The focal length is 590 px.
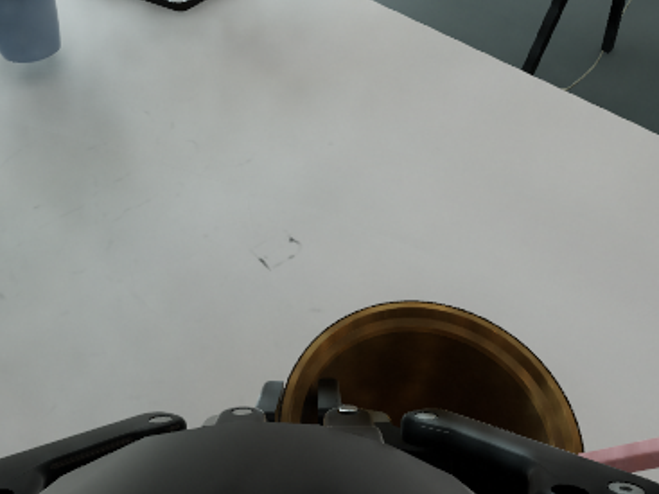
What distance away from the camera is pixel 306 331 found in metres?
0.353

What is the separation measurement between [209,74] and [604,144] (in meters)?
0.361

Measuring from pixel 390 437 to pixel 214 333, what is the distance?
0.742ft

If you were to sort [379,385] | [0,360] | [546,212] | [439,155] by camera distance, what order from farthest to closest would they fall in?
[439,155] > [546,212] > [0,360] > [379,385]

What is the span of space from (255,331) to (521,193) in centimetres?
22.5

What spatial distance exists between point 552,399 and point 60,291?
31.0cm

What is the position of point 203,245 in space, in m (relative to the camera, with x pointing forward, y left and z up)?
(0.402, 0.087, 0.002)

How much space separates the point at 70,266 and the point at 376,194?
0.716ft

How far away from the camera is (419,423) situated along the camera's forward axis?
0.446 feet

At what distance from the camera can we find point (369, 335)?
0.628ft

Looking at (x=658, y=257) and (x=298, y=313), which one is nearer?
(x=298, y=313)

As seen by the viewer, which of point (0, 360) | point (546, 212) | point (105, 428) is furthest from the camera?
point (546, 212)

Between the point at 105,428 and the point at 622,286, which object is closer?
the point at 105,428

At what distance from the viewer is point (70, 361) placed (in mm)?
339

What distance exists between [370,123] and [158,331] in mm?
256

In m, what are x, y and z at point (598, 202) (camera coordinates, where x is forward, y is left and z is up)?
(0.431, -0.197, 0.034)

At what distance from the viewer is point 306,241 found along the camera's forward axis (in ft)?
1.325

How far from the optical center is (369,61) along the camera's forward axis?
57.3cm

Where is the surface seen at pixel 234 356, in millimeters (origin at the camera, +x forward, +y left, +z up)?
(341, 55, -62)

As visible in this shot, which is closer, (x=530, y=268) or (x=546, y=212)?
(x=530, y=268)

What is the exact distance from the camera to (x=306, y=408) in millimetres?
181

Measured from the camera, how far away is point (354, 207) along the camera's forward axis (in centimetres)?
42.7

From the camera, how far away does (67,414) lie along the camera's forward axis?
0.317 metres
